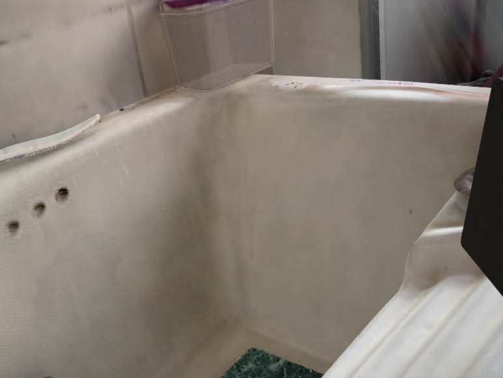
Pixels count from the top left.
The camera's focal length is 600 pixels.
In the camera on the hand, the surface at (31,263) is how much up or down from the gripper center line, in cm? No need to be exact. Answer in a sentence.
Nudge it 21 centimeters down.
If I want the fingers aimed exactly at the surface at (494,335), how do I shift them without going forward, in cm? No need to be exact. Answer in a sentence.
Shift 14 centimeters right and 14 centimeters down.
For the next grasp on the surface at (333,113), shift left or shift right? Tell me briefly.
Looks like right.
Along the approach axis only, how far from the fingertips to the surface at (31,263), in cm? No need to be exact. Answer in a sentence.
The surface at (31,263) is 32 centimeters ahead.
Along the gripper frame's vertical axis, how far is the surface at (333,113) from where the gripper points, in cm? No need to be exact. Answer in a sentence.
It's 11 centimeters down in the gripper's frame.
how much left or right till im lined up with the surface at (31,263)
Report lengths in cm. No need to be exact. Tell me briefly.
13 centimeters left or so.
